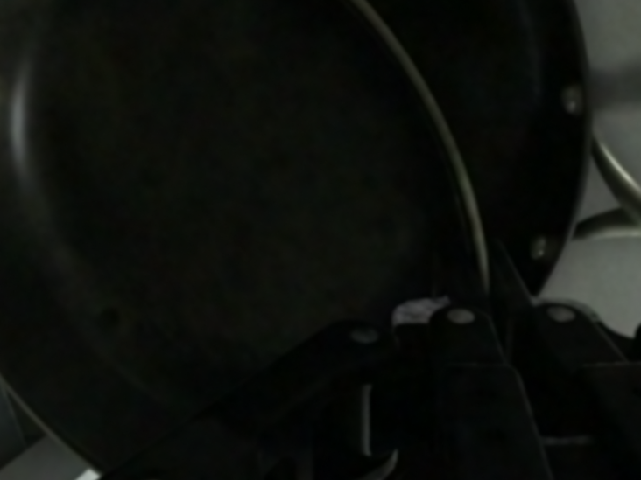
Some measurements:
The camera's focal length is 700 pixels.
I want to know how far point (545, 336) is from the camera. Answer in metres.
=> Roughly 0.122 metres
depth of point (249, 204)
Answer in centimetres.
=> Roughly 22.1 centimetres
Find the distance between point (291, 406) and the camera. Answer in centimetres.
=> Roughly 10.5 centimetres
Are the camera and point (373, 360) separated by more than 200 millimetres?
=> Nope
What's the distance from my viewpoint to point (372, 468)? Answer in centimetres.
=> Roughly 12.6 centimetres
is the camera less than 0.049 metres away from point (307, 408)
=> Nope
